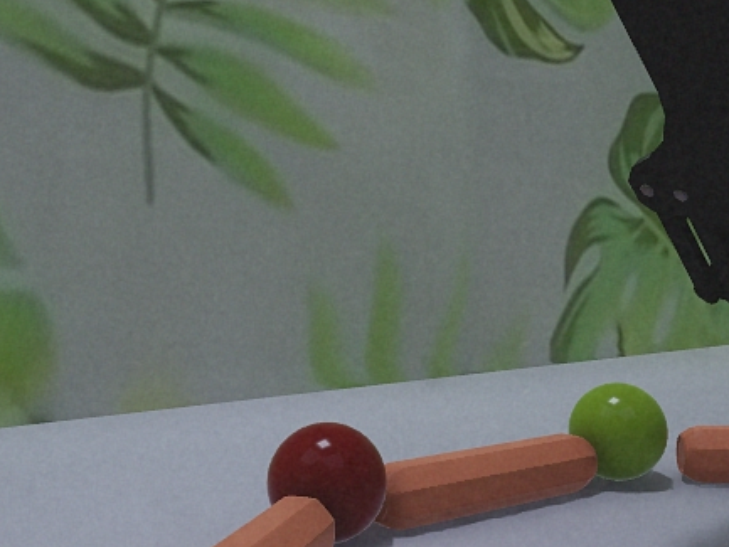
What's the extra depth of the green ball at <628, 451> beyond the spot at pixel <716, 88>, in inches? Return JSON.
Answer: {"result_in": 3.8}
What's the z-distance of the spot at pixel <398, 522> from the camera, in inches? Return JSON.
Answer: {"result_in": 10.5}
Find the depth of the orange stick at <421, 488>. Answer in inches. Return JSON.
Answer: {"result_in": 10.6}
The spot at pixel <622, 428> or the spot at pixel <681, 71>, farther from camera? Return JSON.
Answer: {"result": "spot at pixel <622, 428>"}
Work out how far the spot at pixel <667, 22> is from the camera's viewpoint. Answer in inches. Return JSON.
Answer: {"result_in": 8.1}
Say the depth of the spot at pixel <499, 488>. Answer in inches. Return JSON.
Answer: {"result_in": 11.2}
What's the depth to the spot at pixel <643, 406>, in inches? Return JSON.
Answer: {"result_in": 12.2}
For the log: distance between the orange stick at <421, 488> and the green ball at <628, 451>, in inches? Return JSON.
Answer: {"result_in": 3.2}
